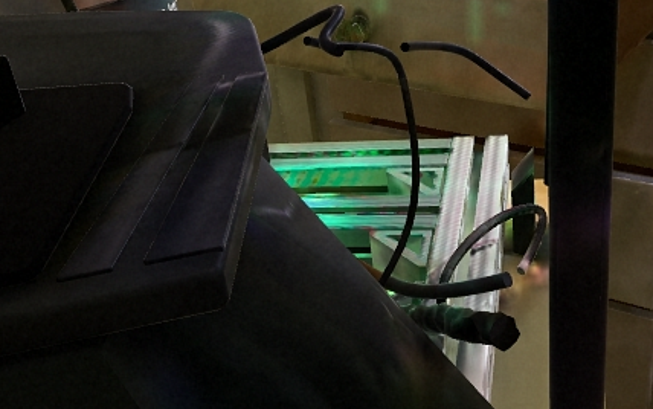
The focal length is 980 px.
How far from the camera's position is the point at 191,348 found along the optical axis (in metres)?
0.30

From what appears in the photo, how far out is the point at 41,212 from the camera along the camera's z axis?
0.29 meters

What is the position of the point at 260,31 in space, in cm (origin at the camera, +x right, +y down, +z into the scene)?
(-7.1, -18.3, 105.2)

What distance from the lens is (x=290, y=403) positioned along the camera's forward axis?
0.33 metres

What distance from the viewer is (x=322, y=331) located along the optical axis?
367 millimetres

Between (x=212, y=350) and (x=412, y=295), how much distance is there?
9.03 inches

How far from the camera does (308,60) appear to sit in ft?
3.38

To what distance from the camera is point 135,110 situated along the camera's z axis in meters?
0.36

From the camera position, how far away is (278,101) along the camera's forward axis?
1.43 m

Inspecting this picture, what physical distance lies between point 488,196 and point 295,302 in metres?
0.28

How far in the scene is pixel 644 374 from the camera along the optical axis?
1.27 meters

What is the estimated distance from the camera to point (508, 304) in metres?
0.58

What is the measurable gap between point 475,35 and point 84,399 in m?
0.69

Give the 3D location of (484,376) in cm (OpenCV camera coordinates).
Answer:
(7.7, 8.4, 48.0)

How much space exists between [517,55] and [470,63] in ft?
0.16

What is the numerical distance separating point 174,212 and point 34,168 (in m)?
0.06

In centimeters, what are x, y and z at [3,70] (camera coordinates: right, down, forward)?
(-11.4, -4.7, 34.4)

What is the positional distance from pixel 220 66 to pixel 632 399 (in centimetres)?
106.6
